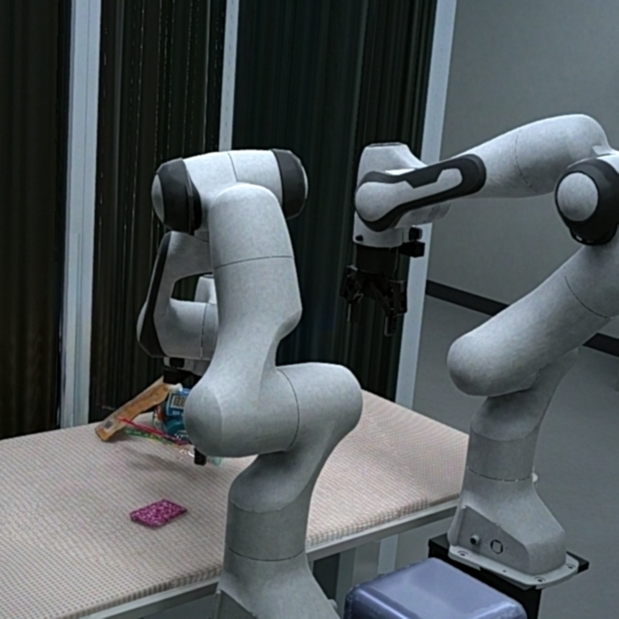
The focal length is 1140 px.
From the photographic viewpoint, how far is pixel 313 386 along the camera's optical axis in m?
1.48

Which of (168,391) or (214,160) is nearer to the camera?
(214,160)

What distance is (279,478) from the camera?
1.50m

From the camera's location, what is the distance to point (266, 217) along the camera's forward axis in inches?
58.45

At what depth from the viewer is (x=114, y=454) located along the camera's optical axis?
216.8 centimetres

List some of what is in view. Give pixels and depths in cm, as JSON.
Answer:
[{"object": "orange brown pouch", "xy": [104, 432], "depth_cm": 223.6}, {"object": "pink patterned rectangle", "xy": [168, 510], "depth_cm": 193.6}]

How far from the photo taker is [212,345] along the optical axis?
1.90 meters

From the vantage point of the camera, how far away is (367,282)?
2046mm

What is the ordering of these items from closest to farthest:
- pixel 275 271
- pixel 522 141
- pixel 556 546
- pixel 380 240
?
pixel 275 271 → pixel 522 141 → pixel 556 546 → pixel 380 240

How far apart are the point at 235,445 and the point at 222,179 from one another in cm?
37.2

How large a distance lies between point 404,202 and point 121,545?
0.71 metres

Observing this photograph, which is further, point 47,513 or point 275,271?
point 47,513

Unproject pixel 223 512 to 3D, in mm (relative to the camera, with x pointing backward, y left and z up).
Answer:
(-1965, 148, -350)

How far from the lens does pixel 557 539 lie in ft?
5.97

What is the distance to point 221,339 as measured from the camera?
147.9 cm

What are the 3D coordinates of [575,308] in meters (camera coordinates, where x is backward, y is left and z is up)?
(-1.668, -0.391, 0.002)

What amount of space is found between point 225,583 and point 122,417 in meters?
0.77

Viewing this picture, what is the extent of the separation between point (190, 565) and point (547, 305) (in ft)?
2.23
